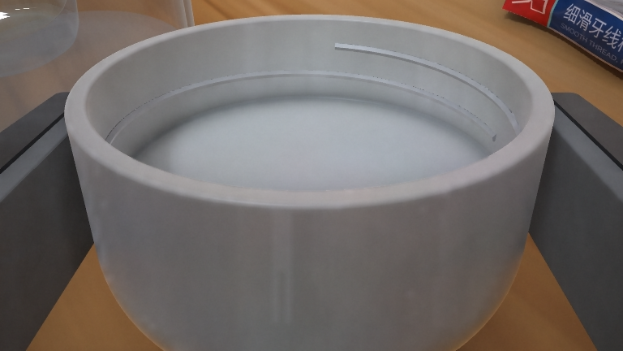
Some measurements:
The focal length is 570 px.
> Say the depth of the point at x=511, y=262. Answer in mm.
Roughly 67 millimeters.
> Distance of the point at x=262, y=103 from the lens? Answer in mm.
About 106 millimeters from the camera.
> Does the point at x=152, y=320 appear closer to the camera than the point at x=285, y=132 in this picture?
yep
